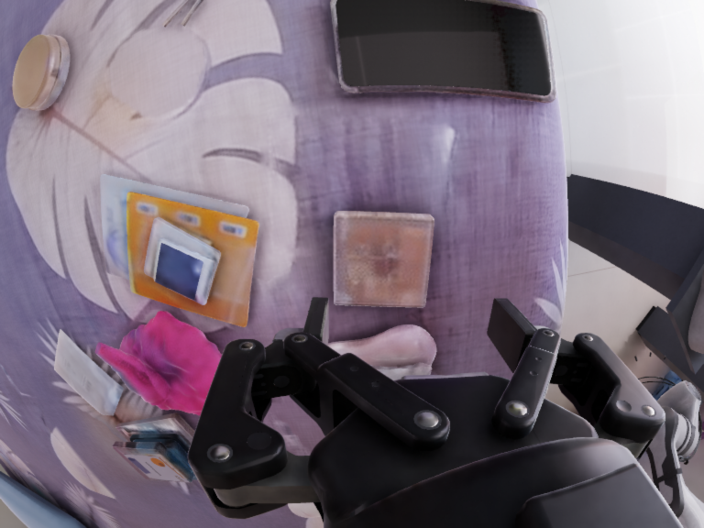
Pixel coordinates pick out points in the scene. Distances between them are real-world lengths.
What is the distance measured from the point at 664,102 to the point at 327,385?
1.103 meters

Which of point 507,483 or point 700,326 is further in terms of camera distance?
point 700,326

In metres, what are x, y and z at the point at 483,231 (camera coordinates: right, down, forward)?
(0.098, -0.024, 0.230)

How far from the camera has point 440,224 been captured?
0.753 ft

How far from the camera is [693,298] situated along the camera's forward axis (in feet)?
0.758

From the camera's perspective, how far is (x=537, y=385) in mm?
81

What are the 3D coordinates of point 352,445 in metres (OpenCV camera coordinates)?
(0.000, 0.044, 0.072)

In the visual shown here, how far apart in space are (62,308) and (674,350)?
1.336 meters

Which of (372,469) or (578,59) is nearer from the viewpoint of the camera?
(372,469)

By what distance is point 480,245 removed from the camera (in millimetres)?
234

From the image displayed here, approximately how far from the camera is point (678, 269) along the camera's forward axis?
10.96 inches

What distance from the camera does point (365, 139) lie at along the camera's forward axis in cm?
21.1

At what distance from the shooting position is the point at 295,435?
0.313 m

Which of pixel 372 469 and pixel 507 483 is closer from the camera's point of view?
pixel 507 483

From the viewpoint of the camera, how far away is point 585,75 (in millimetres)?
544

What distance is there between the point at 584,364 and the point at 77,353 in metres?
0.472

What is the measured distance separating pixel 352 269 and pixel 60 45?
0.343m
